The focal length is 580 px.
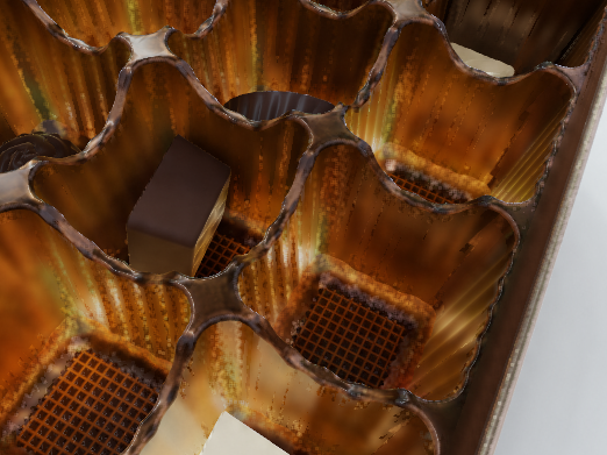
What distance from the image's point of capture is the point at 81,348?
0.447ft

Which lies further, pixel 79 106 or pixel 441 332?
pixel 79 106

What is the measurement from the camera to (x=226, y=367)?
10.9 cm

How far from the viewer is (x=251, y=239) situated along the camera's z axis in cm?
15.5

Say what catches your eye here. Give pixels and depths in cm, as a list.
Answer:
- dark rectangular chocolate [188, 206]: 12.9 cm

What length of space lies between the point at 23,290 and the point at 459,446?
8.8 cm

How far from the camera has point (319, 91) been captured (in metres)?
0.168

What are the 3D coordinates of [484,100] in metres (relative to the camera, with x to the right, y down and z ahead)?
(0.045, -0.032, 0.145)

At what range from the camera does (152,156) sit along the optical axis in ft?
0.461

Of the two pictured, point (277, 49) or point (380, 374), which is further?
point (277, 49)

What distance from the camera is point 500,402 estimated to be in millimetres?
81

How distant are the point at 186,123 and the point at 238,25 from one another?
0.036 metres

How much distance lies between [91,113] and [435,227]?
0.307ft

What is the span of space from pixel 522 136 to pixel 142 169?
0.095 meters

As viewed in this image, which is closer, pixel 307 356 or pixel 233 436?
pixel 233 436

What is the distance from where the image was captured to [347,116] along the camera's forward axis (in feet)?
0.401

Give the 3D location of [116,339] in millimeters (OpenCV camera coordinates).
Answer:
(-44, 26, 135)

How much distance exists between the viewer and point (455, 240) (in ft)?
0.398
